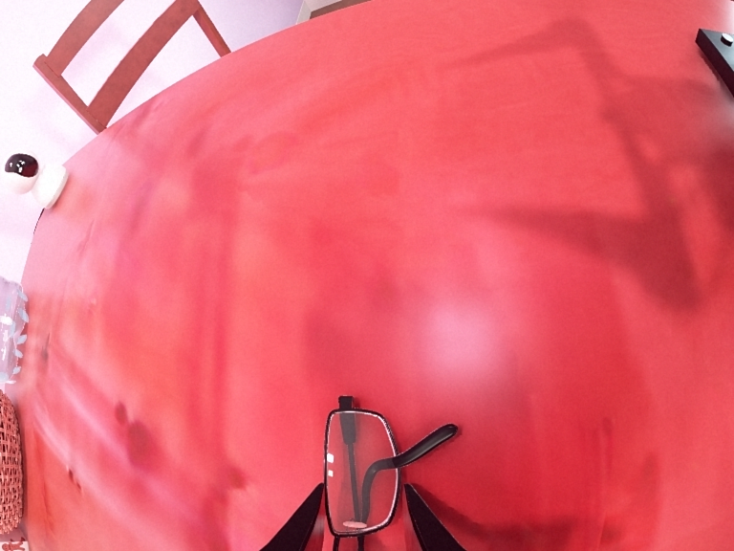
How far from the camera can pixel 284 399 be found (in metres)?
0.14

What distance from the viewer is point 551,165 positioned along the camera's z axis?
133 mm

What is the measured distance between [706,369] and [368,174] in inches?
6.92

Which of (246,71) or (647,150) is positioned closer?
(647,150)

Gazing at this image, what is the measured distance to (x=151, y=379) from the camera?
181 millimetres

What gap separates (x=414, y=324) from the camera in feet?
0.44

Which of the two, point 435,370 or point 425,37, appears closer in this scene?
point 435,370

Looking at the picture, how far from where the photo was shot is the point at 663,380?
0.09m

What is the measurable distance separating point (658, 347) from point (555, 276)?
0.168 feet

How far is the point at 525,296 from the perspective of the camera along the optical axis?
0.12m

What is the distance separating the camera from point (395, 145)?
0.546 ft

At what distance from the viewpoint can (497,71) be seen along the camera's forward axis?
160mm

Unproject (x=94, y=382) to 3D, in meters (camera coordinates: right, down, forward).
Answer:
(-0.217, 0.085, 0.207)

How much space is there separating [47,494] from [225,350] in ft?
1.12

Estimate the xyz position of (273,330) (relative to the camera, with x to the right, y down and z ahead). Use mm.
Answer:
(-44, 26, 158)

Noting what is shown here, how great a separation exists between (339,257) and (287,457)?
0.09 m

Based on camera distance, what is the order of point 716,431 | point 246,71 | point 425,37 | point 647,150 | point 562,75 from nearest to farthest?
point 716,431 < point 647,150 < point 562,75 < point 425,37 < point 246,71
